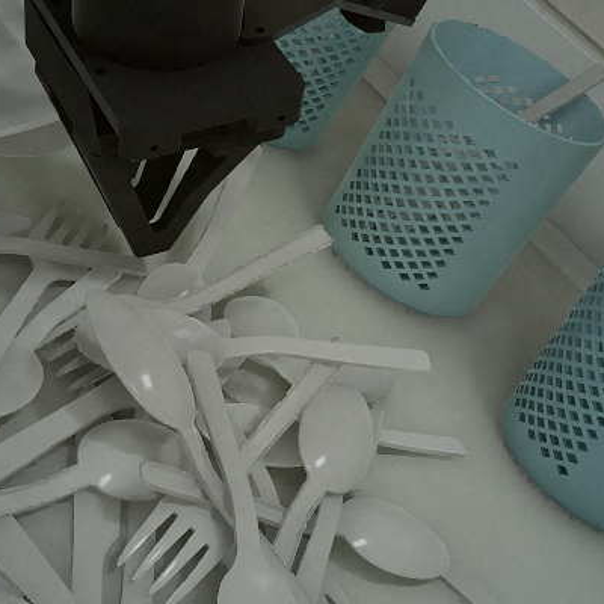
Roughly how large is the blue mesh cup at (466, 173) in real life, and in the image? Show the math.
Real size ≈ 13.7 cm
Edges: (393, 301), (535, 54)
Apparent size = sqrt((535 - 393)^2 + (301 - 54)^2) = 285 px
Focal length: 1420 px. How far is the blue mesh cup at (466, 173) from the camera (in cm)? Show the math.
Depth = focal length * real size / apparent size = 1420 * 13.7 / 285 = 68.3 cm
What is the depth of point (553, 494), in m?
0.574
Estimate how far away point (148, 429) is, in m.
0.471
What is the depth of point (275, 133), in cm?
48.0
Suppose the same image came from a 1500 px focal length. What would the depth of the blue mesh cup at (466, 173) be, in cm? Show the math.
Depth = focal length * real size / apparent size = 1500 * 13.7 / 285 = 72.1 cm
